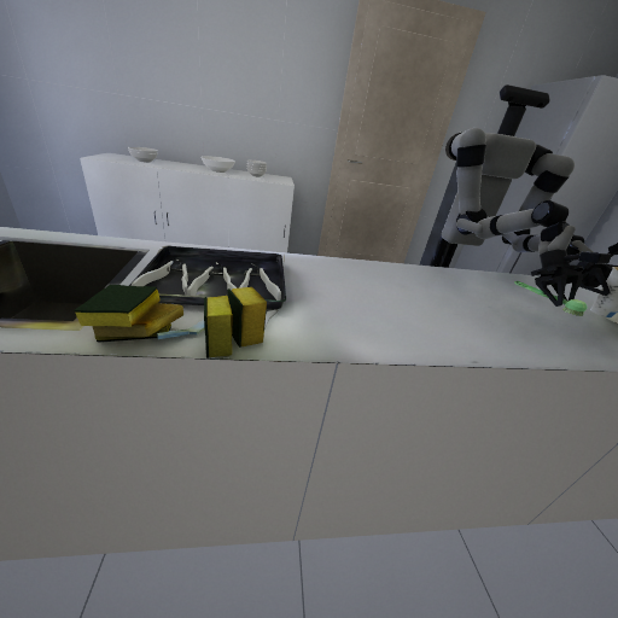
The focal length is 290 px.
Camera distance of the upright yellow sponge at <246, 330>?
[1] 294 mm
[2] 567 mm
2
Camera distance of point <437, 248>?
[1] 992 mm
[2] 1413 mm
2
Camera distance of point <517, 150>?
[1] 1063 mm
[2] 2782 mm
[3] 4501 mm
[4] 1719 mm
1
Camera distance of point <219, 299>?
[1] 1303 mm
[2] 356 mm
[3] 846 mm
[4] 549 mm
4
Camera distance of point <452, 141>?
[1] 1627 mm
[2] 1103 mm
2
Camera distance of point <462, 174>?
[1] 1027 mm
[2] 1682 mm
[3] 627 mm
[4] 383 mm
1
